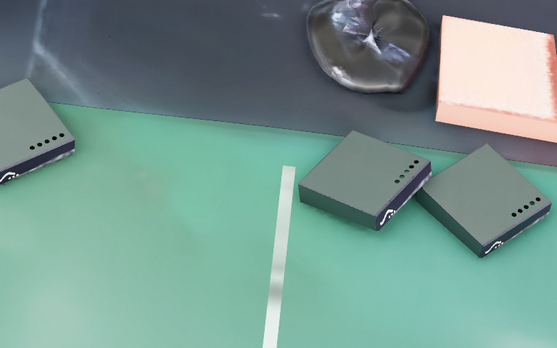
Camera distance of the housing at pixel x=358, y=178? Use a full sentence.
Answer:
Along the camera's viewing axis, the housing at pixel x=358, y=178 is 2.38 m out.
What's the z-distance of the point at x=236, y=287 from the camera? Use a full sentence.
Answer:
The scene depth at the point at x=236, y=287 is 2.32 m.
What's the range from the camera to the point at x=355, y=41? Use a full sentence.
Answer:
The point at x=355, y=41 has a depth from the camera of 2.55 m.
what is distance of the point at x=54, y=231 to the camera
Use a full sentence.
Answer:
The distance between the lens and the point at x=54, y=231 is 2.35 m.
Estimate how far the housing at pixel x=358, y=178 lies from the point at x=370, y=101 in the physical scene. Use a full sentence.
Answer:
The straight-line distance between the point at x=370, y=101 and the housing at pixel x=358, y=178 is 0.16 m.
